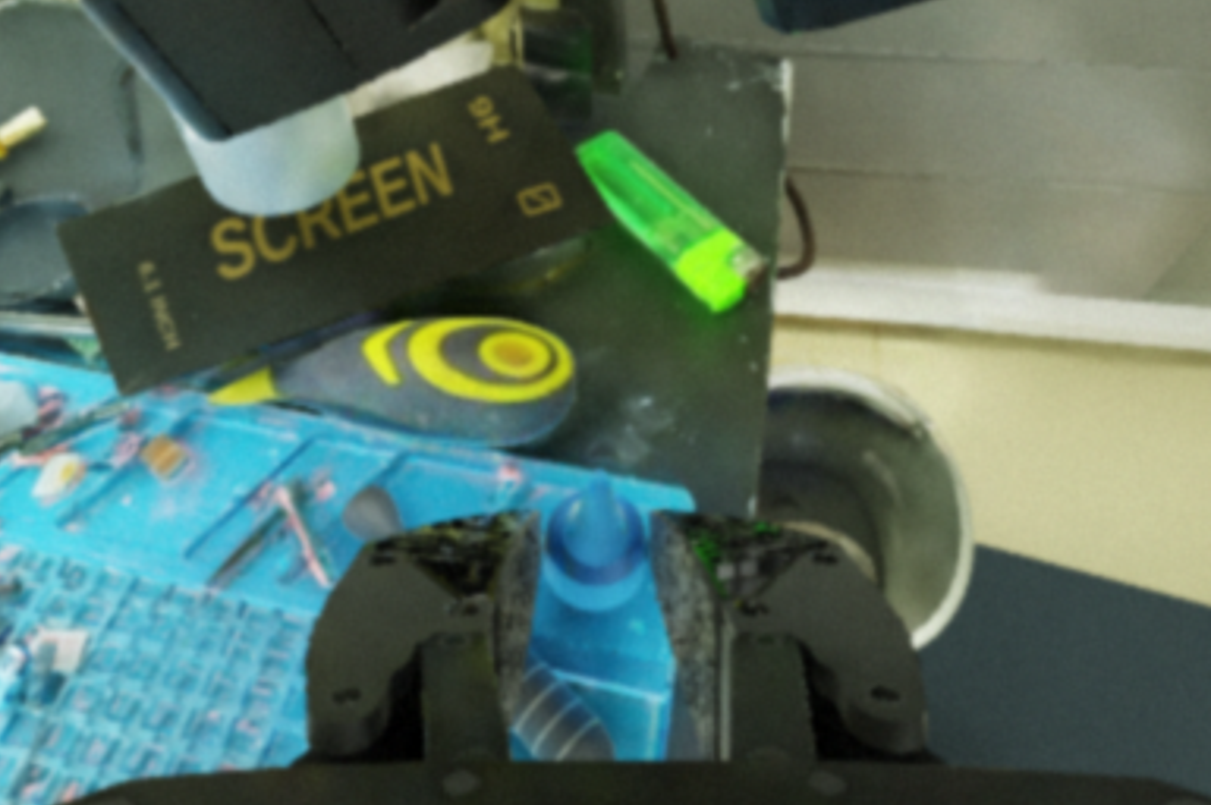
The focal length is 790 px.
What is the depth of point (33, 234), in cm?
27.5
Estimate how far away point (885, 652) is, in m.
0.10
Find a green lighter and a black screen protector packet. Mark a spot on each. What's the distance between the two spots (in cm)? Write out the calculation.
Green lighter: pixel (709, 246), depth ≈ 25.5 cm
Black screen protector packet: pixel (388, 231), depth ≈ 23.3 cm
Difference in the image plane ≈ 9.9 cm
Depth difference = 25.5 - 23.3 = 2.2 cm
Total distance = sqrt(difference in the image plane^2 + depth difference^2) = sqrt(9.9^2 + 2.2^2) = 10.1 cm
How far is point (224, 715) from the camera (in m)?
0.18
